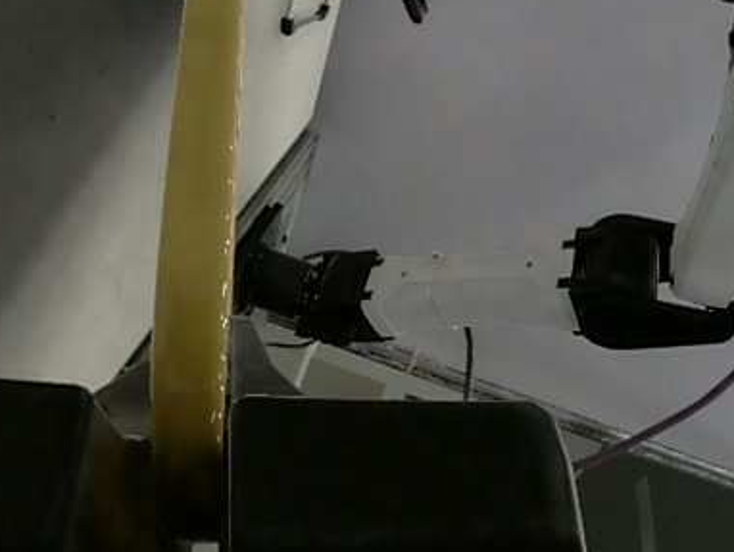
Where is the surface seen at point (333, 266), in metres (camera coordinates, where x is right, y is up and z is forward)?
(-0.033, 0.009, 0.653)

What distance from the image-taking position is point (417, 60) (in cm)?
83.2

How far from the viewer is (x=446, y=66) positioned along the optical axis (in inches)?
32.67

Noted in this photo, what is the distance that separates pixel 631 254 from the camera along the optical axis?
496 mm

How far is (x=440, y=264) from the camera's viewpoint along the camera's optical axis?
588mm

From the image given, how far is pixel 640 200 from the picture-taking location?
872mm

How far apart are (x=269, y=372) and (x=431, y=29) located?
780 millimetres

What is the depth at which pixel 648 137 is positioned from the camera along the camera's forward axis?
82.6cm

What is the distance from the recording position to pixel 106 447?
4.1cm

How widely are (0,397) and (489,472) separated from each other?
2.9cm

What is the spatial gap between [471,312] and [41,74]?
1.430ft

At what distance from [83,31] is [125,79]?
51mm

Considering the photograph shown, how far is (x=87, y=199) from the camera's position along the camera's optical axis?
0.880 ft

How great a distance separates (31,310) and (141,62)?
119 mm

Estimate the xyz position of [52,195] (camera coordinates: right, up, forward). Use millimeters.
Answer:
(-120, 32, 235)

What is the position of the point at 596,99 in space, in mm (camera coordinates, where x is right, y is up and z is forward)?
(302, 224, 815)

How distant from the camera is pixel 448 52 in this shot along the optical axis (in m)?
0.820
